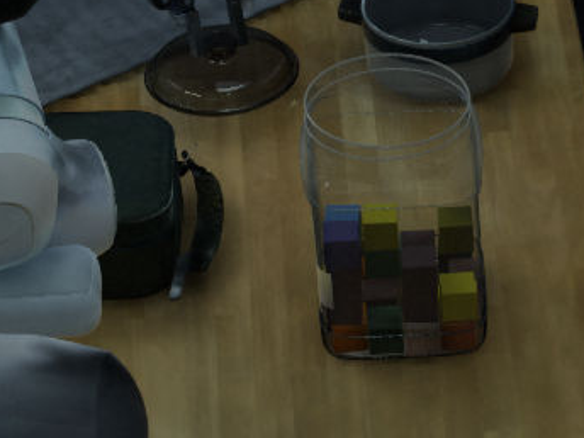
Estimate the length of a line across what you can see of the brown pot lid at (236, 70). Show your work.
Physical span ~ 12.4 cm
Opposite edges: (146, 70), (298, 70)
Span in the image = 298 - 146 = 152 px
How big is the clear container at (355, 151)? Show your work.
Physical span ~ 22.1 cm
Opposite edges: (387, 52), (397, 357)
Span in the image = sqrt((397 - 387)**2 + (357 - 52)**2) = 305 px
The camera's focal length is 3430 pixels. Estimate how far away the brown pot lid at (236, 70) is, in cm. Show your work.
Depth = focal length * physical span / span in the image = 3430 * 12.4 / 152 = 279.8 cm
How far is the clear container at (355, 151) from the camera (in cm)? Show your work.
Depth = focal length * physical span / span in the image = 3430 * 22.1 / 305 = 248.5 cm
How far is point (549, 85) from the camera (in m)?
2.767
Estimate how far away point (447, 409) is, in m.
2.440
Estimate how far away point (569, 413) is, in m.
2.426
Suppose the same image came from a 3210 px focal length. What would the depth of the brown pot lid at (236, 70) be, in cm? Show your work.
Depth = focal length * physical span / span in the image = 3210 * 12.4 / 152 = 261.9 cm
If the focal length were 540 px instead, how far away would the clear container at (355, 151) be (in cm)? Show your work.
Depth = focal length * physical span / span in the image = 540 * 22.1 / 305 = 39.1 cm
